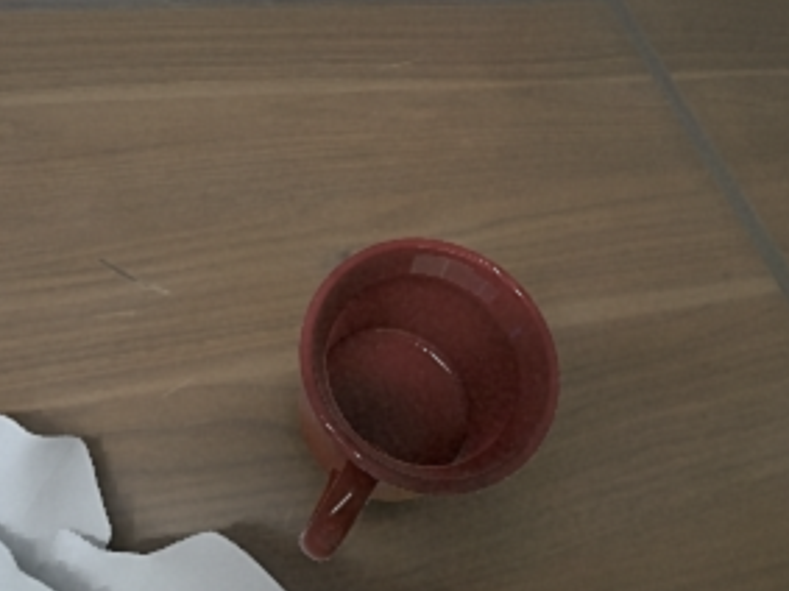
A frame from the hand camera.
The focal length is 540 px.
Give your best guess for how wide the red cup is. about 10.1 cm
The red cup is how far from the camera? about 25.8 cm
